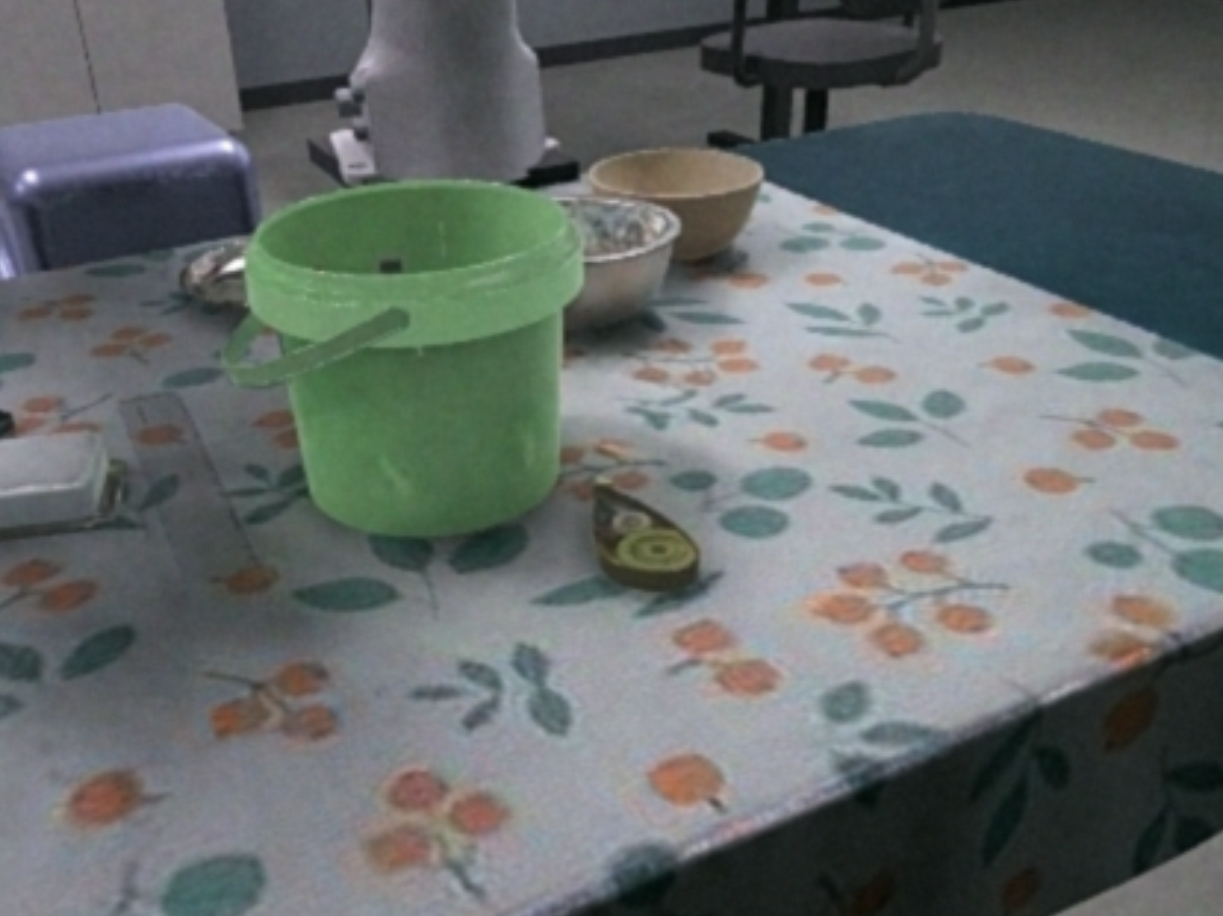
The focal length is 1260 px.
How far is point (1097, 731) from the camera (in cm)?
46.8
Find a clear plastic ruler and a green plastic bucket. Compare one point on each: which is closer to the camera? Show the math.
Clear plastic ruler: at (169, 460), depth ≈ 62.2 cm
Green plastic bucket: at (446, 387), depth ≈ 51.6 cm
Comparison: 51.6 < 62.2
Answer: green plastic bucket
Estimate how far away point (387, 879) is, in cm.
38.3
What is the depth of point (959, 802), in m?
0.444
